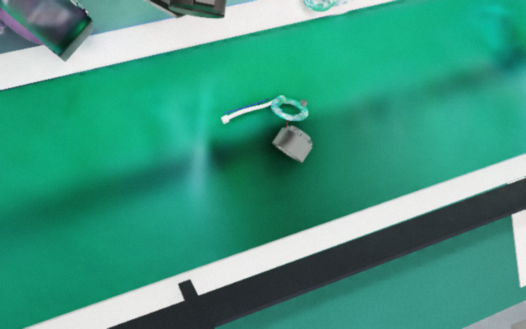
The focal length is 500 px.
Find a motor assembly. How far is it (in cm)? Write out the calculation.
Position in the image: (287, 140)
Edge pixels: (291, 98), (292, 157)
Span in pixels = √((292 − 291)² + (157 − 98)²) = 59 px
Actual span ≈ 9.3 cm
Depth = focal length × actual span / span in pixels = 500 × 9.3 / 59 = 78.8 cm
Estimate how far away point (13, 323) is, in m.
0.716
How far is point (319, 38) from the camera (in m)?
0.799
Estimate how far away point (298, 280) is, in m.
0.699
